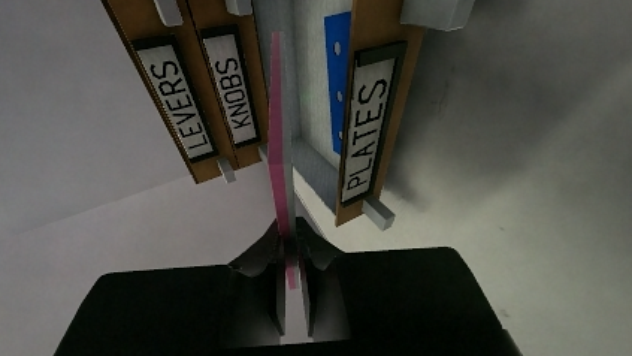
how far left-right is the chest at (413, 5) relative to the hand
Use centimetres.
7 cm right
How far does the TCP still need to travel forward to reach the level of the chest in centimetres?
7 cm
